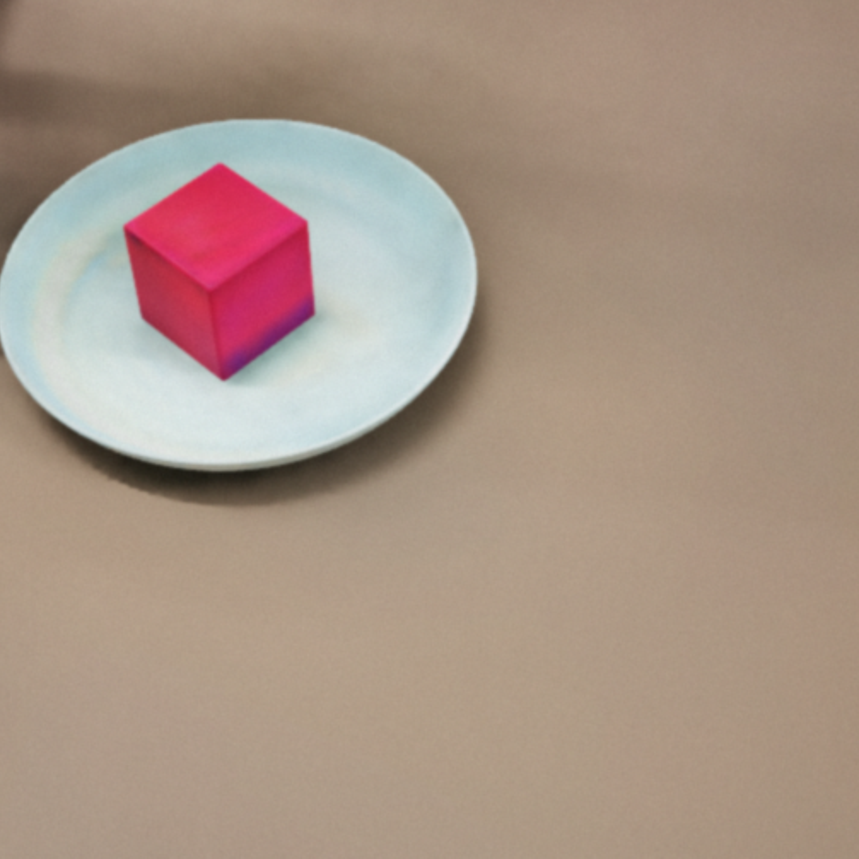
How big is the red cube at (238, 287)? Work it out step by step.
Actual span ≈ 6.9 cm
Edges: (169, 194), (278, 342)
Span in pixels = √((278 − 169)² + (342 − 194)²) = 184 px
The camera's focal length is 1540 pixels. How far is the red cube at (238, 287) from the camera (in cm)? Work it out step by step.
Depth = focal length × actual span / span in pixels = 1540 × 6.9 / 184 = 57.8 cm
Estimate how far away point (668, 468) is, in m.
0.544
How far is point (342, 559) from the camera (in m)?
0.525
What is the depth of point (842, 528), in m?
0.523
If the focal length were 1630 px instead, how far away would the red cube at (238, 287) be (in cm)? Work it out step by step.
Depth = focal length × actual span / span in pixels = 1630 × 6.9 / 184 = 61.1 cm
